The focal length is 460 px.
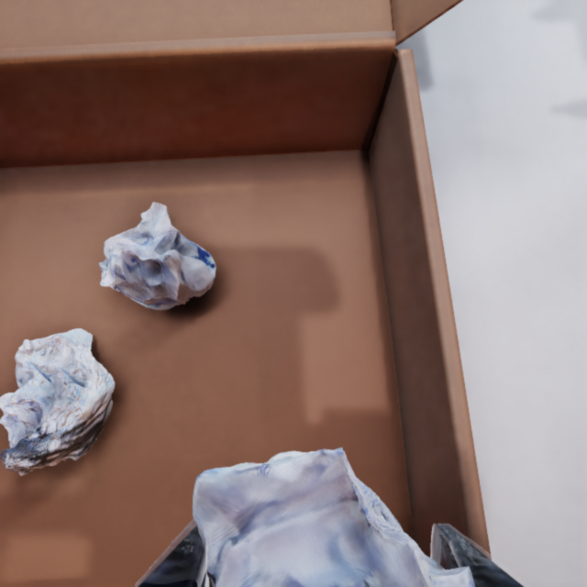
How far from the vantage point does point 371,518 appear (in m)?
0.070

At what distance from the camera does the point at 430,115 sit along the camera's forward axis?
0.228m

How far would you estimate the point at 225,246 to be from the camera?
20.7 cm

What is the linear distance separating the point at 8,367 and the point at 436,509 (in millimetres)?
174

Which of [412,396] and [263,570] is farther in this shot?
[412,396]

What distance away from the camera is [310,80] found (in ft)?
0.577

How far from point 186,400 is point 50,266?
0.085 metres

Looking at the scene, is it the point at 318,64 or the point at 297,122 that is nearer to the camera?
the point at 318,64

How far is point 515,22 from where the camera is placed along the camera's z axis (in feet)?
0.792

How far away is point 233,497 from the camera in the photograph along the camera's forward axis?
0.073m

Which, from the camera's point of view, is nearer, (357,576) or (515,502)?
(357,576)

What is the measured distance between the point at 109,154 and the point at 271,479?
0.184 meters

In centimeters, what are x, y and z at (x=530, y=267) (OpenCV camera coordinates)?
(10.7, -1.2, 20.9)

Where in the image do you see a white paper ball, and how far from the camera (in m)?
(184, 270), 0.182 m

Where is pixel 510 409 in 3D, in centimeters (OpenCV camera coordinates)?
(9.1, 4.9, 19.4)

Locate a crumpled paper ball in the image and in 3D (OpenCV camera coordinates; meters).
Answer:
[46, 375], at (-0.096, 0.032, 0.181)

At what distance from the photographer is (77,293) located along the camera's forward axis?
0.659ft

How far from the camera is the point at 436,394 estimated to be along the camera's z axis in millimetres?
144

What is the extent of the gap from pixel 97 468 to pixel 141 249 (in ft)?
0.287
